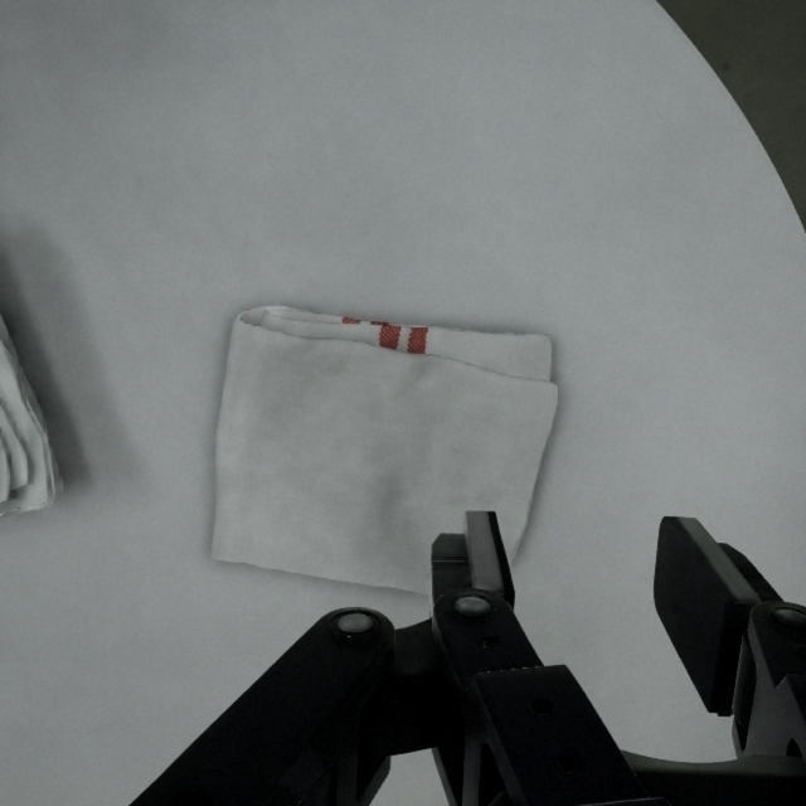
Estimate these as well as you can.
1. Tell me how the hand must move, in its own frame, to be at point (103, 343). Give it in centimetres.
18.7 centimetres to the left / 0.1 centimetres up / 22.8 centimetres forward
2. Quick sanity check: is point (562, 486) closer than 60 centimetres to the end effector tips? Reply YES or NO.
YES
3. how far is point (217, 435) away from the gripper tips
Give it in centimetres.
approximately 27.0 centimetres
